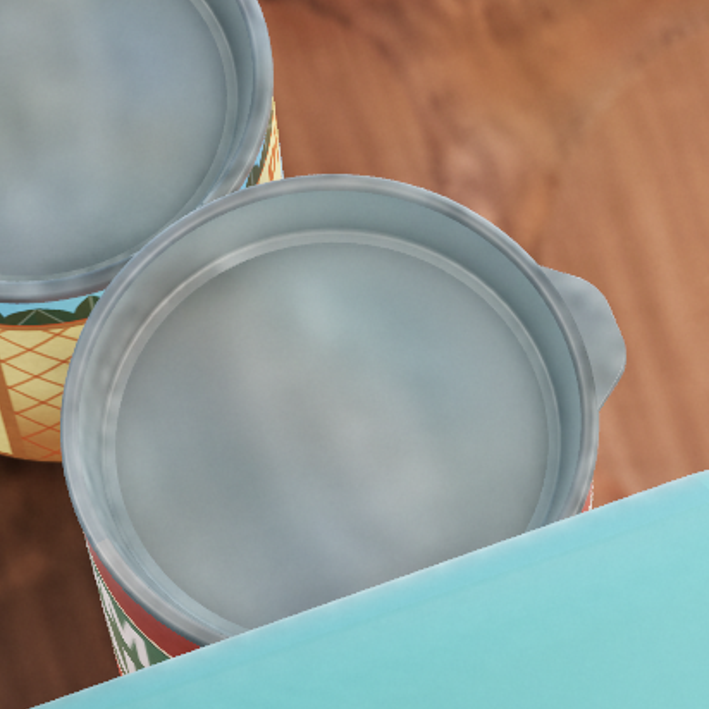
> How far is the spot at pixel [520, 343] from me, looking through this camera, in inches?
Approx. 20.5in.
> Say the depth of the spot at pixel [114, 355]. (Unit: inches)
Approx. 20.4in.
> Estimate how far from the lens the spot at pixel [412, 443] is. (Unit: inches)
Approx. 20.3in.
> How far does the spot at pixel [365, 293] lie from the point of view of this shot, in inches?
Approx. 20.6in.
> what depth is the spot at pixel [525, 312] at
(Unit: inches)
Approx. 20.4in.
